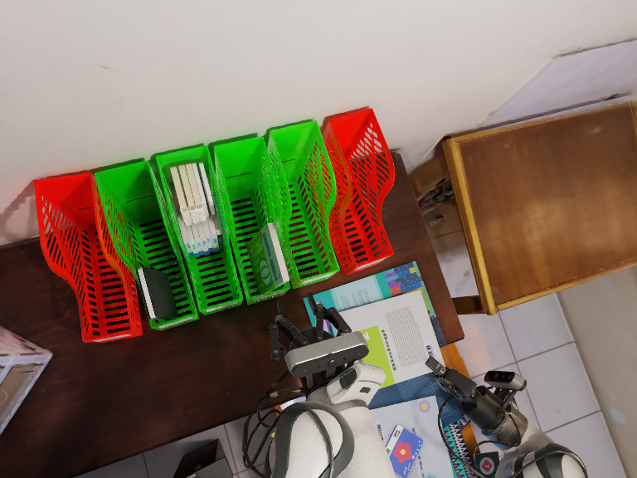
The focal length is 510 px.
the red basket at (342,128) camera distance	92.8 cm
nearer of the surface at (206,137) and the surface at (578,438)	the surface at (206,137)
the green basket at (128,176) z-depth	83.6 cm
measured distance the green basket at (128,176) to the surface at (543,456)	89.3 cm
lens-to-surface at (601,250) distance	128.7 cm
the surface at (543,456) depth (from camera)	94.0 cm
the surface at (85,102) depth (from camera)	61.3 cm
